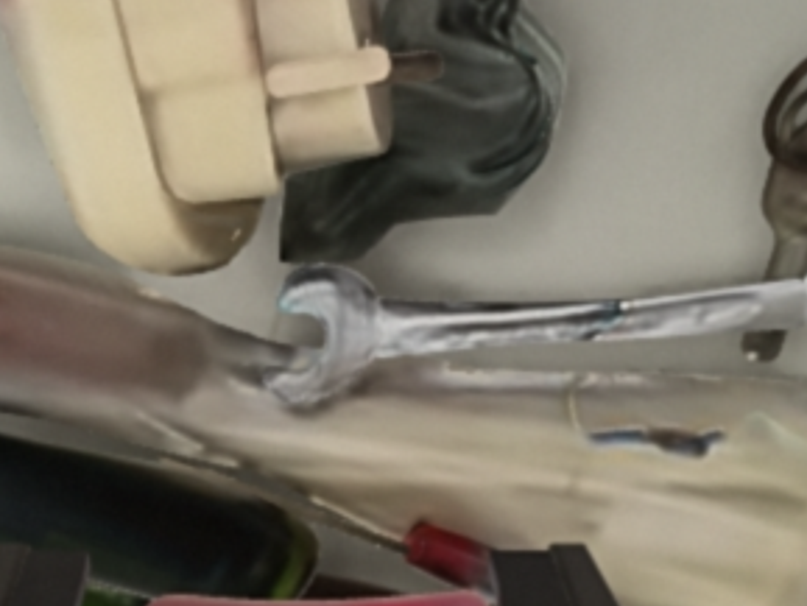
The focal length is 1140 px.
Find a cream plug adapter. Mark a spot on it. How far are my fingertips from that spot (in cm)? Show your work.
Where the fingertips would meet: pixel (288, 604), depth ≈ 15.0 cm
Cream plug adapter: pixel (247, 18), depth ≈ 15.6 cm
Ahead = object depth − fingertip depth = 15.6 − 15.0 = 0.6 cm
Right of the fingertips ≈ -0.6 cm
Down from the fingertips ≈ -7.9 cm
Straight-line distance = √(ahead² + right² + down²) = √(0.6² + (-0.6)² + (-7.9)²) = 7.9 cm
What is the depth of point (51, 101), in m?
0.161
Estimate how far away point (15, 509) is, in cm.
20.9
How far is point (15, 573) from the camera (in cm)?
13.7
